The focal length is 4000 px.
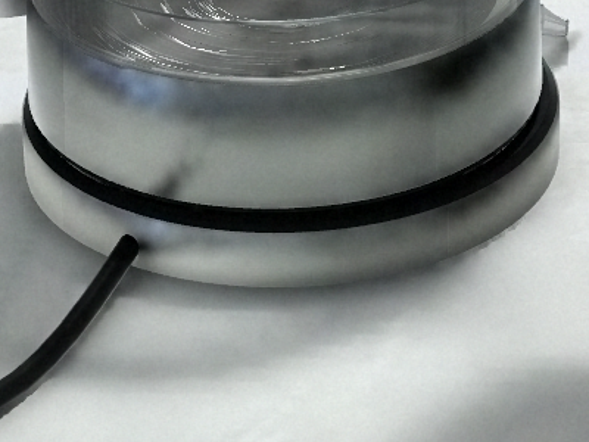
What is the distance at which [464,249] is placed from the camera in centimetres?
113.1

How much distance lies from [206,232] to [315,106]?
1.95 inches

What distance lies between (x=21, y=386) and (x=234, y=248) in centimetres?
8.1

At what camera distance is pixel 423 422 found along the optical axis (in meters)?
1.05

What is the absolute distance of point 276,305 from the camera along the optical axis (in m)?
1.11

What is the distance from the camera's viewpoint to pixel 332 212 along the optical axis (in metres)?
1.11

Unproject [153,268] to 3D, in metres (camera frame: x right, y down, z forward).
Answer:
(-0.040, 0.013, 1.125)

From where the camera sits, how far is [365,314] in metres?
1.10

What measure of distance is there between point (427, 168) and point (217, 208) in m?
0.06

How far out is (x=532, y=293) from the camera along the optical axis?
111.0 centimetres

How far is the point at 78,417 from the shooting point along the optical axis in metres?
1.06

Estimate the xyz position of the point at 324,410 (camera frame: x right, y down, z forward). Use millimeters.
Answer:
(8, 50, 1061)

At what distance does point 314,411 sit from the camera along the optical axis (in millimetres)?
1061

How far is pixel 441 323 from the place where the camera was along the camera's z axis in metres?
1.10

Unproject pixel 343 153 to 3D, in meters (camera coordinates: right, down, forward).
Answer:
(0.014, -0.018, 1.101)

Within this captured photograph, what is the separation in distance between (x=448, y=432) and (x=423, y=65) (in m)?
0.11
